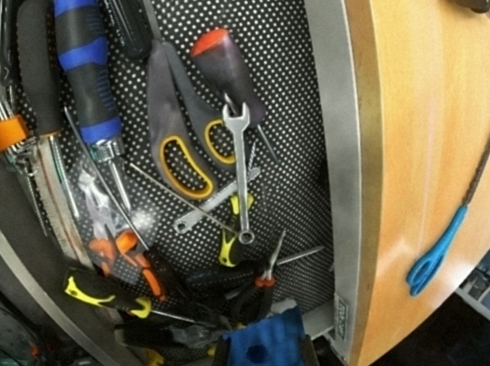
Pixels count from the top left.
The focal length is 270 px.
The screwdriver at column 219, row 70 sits 18.1 centimetres from the gripper's fingertips.
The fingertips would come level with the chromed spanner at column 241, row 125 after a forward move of 9.6 centimetres.
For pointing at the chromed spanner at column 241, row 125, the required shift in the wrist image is up.
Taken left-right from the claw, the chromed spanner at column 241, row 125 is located 1.7 centimetres to the left.
